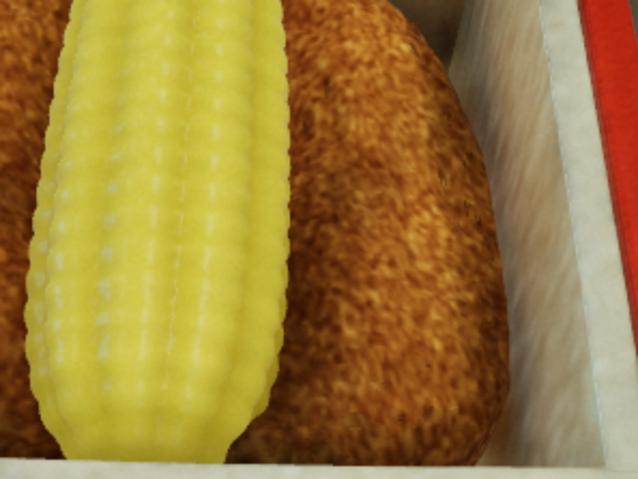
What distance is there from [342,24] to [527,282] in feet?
0.184

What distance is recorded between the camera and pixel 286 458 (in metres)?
0.155

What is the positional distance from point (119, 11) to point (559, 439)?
3.16 inches

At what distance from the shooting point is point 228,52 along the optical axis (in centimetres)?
16.2

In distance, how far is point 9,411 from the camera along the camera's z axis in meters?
0.161

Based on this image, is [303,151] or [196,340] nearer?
[196,340]

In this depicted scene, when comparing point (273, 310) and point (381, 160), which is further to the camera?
point (381, 160)

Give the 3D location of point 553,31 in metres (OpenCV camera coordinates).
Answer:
(0.031, -0.027, 0.163)

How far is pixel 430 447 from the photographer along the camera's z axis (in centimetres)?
16.5

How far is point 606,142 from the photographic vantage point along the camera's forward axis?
15.4 cm

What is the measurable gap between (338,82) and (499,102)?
0.082 feet

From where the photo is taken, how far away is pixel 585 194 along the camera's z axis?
0.493 ft

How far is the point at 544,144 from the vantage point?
16.2cm

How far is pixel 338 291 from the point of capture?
0.547ft

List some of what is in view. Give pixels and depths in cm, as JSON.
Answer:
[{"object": "yellow toy corn", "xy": [207, 172], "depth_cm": 15.3}]

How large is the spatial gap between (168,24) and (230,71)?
0.035ft

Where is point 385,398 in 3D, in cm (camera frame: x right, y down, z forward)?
(0.9, 2.1, 16.1)

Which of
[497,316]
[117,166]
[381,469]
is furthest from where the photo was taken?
[497,316]
